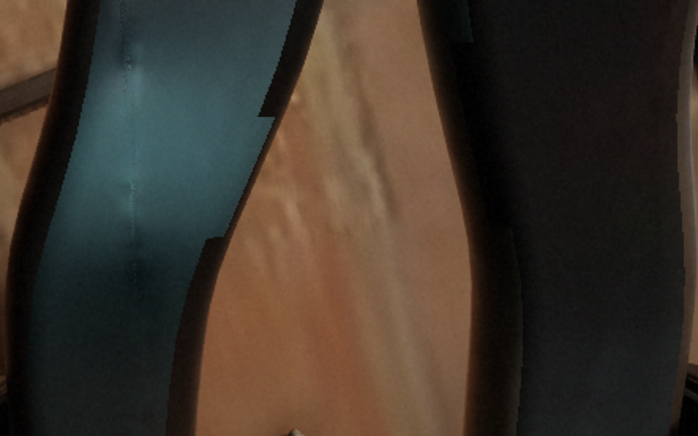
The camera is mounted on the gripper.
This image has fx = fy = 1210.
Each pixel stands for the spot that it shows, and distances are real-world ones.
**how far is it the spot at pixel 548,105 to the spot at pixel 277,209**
The real-world distance between the spot at pixel 548,105 and the spot at pixel 277,209 is approximately 10.0 cm.

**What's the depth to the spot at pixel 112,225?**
The camera sees the spot at pixel 112,225 at a depth of 8.4 cm.

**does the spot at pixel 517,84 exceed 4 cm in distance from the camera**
Yes

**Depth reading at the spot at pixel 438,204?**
By my estimate, the spot at pixel 438,204 is 18.7 cm from the camera.

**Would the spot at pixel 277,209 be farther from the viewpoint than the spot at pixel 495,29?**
Yes

